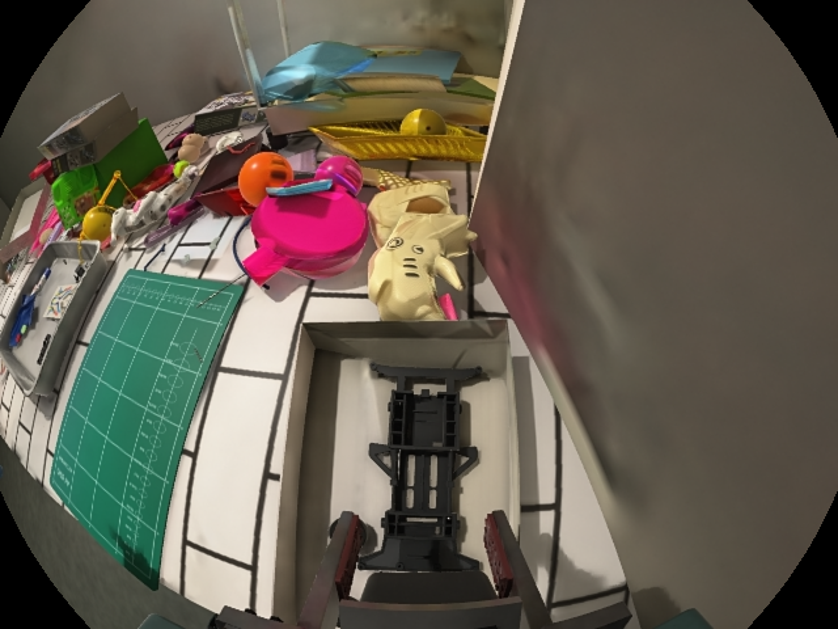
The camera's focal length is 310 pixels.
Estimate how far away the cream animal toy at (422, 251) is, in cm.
24.7
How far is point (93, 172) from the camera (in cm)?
27.8
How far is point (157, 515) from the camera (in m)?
0.15
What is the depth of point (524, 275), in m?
0.22
